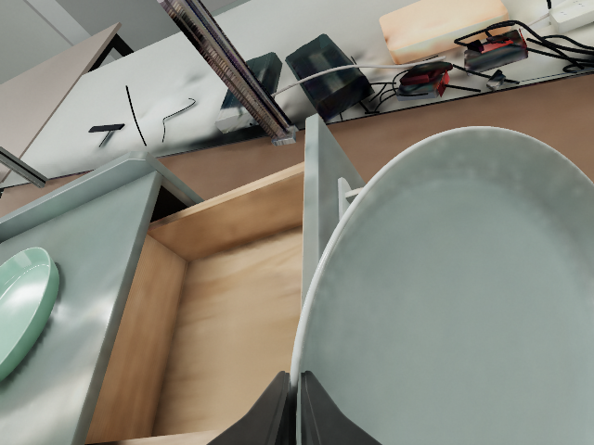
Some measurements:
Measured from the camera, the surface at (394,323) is 15.0 centimetres away.
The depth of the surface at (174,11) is 76.2 centimetres.
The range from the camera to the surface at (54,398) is 39.3 centimetres.
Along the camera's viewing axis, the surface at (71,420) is 36.5 centimetres out.
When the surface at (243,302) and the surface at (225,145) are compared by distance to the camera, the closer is the surface at (243,302).
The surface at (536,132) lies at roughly 67.3 centimetres from the camera.
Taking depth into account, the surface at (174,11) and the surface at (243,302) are 53.8 centimetres apart.
